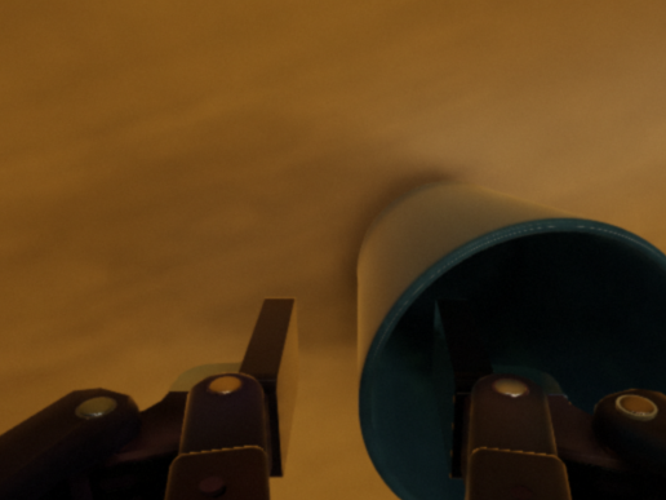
Q1. How much distance separates the camera from the surface at (433, 41)?
[a] 35.1 cm
[b] 10.3 cm
[c] 64.8 cm
[d] 19.0 cm
A1. [d] 19.0 cm

Q2. Give me the fingertip distance to the surface at (176, 283).
[a] 8.4 cm
[b] 4.8 cm
A2. [a] 8.4 cm

Q3. Find the left/right offset of the surface at (433, 41) relative to the tips of the gripper.
[a] right: 2.0 cm
[b] left: 2.0 cm
A3. [a] right: 2.0 cm

Q4. How far sideways must you move the gripper to be aligned with the surface at (149, 208)?
[a] right: 6.6 cm
[b] left: 6.6 cm
A4. [b] left: 6.6 cm

